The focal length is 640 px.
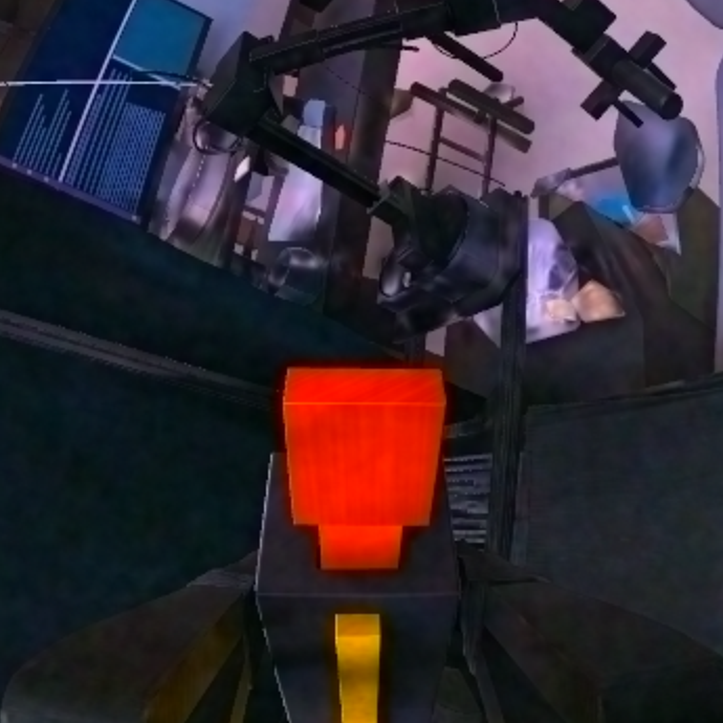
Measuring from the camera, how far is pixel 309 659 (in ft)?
0.394

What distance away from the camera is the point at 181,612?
3.83 inches

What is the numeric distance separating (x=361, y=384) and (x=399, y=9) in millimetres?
480

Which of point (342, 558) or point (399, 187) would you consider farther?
point (399, 187)

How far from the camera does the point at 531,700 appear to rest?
0.104 m

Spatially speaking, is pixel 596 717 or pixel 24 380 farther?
pixel 24 380

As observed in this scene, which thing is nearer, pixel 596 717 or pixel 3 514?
pixel 596 717

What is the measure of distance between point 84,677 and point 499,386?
0.611 metres

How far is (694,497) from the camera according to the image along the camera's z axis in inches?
17.65

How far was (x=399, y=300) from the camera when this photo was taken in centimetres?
80.9

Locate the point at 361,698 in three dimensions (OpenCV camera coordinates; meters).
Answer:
(0.000, 0.071, 0.123)

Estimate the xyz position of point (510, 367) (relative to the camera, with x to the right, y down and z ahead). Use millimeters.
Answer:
(153, 6, 647)

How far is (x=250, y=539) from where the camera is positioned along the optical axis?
67.3 centimetres

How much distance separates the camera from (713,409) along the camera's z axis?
456 mm

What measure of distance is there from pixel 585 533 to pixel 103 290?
0.553 metres

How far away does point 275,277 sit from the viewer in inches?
46.33

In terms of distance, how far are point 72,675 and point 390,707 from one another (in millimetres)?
92
